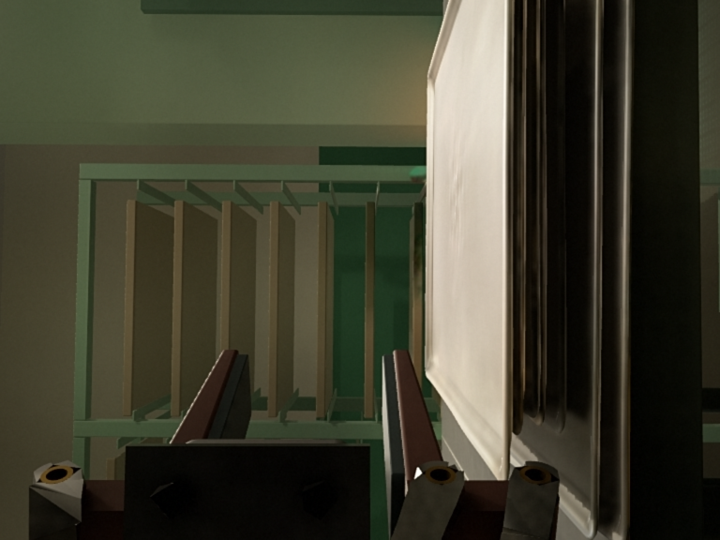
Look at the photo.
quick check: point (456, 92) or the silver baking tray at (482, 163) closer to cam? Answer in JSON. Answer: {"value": "silver baking tray at (482, 163)"}
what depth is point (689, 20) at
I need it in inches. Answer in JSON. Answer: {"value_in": 16}
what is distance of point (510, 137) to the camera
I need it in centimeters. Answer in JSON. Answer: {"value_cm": 37}
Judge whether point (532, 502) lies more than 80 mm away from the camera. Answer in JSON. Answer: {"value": true}
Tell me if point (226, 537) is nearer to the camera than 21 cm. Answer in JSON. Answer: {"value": true}
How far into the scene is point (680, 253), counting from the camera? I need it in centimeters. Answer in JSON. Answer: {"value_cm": 39}
